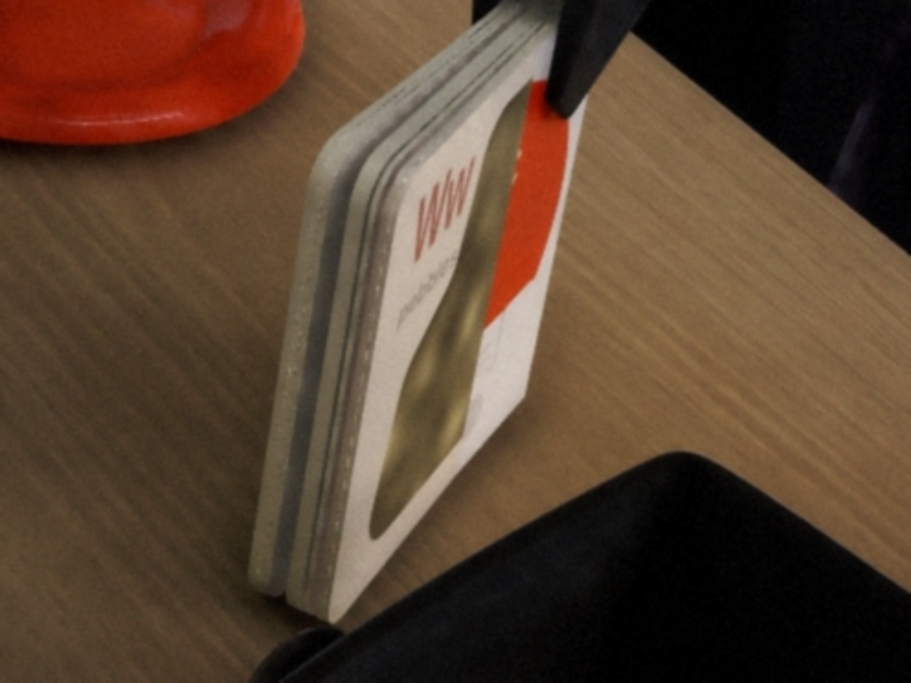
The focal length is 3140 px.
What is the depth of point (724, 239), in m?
0.722
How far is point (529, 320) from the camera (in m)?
0.624
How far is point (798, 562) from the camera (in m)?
0.522
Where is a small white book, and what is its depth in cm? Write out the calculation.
Pixel: (368, 362)
Opposite edges: (350, 607), (471, 27)
Apparent size = sqrt((471 - 350)^2 + (607 - 27)^2) = 592 px
Physical size ≈ 11.0 cm
Depth = focal length * physical size / apparent size = 3140 * 11.0 / 592 = 58.3 cm
